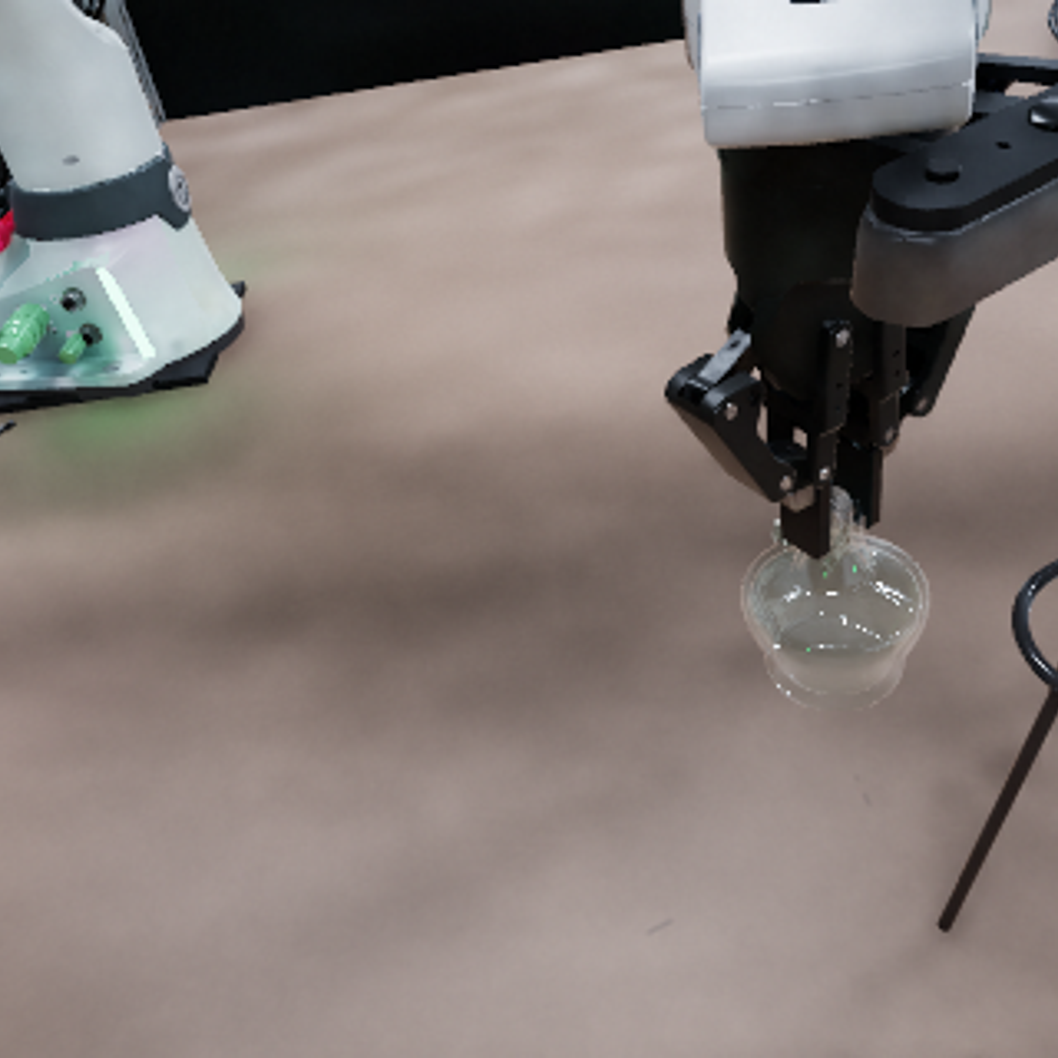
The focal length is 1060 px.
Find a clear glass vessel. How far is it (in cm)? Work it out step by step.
Position in the image: (857, 593)
Edges: (774, 545), (898, 682)
Apparent span = sqrt((898 - 774)**2 + (682 - 545)**2) = 185 px
Physical span ~ 7.9 cm
Distance from the camera = focal length * physical span / apparent span = 1060 * 7.9 / 185 = 45.3 cm
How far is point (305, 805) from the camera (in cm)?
49.8
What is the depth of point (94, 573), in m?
0.663
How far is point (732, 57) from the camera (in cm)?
25.5
